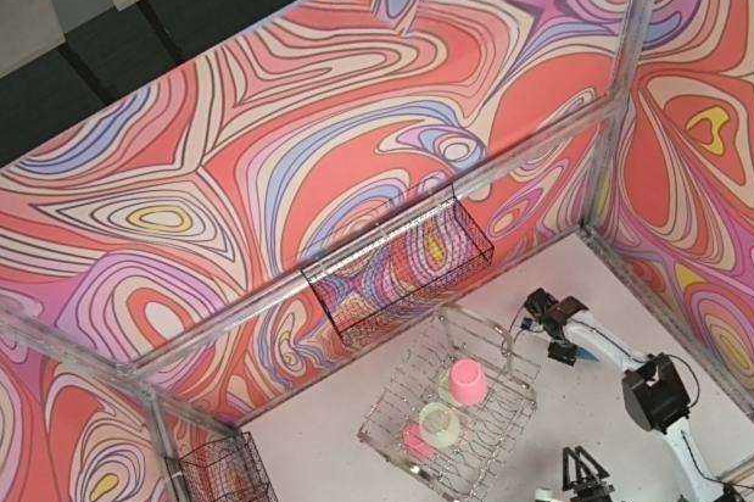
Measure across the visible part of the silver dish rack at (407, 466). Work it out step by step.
Actual size: about 32.8 cm
Opposite edges: (412, 477), (507, 331)
Apparent size = sqrt((507 - 412)^2 + (477 - 331)^2) = 174 px
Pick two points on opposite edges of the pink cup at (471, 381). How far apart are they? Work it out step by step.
Actual size: about 7.6 cm
Opposite edges: (448, 381), (486, 381)
Apparent size = 486 - 448 = 38 px
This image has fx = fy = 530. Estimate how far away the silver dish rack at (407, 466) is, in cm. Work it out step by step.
Depth = focal length * actual size / apparent size = 530 * 32.8 / 174 = 99.9 cm
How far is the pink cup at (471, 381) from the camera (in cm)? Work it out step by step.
Depth = focal length * actual size / apparent size = 530 * 7.6 / 38 = 106.0 cm
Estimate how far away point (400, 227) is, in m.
1.107
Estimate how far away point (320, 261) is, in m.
1.111
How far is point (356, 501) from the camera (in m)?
1.343
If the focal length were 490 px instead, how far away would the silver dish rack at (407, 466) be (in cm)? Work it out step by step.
Depth = focal length * actual size / apparent size = 490 * 32.8 / 174 = 92.4 cm
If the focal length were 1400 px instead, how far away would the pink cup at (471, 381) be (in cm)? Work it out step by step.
Depth = focal length * actual size / apparent size = 1400 * 7.6 / 38 = 280.0 cm
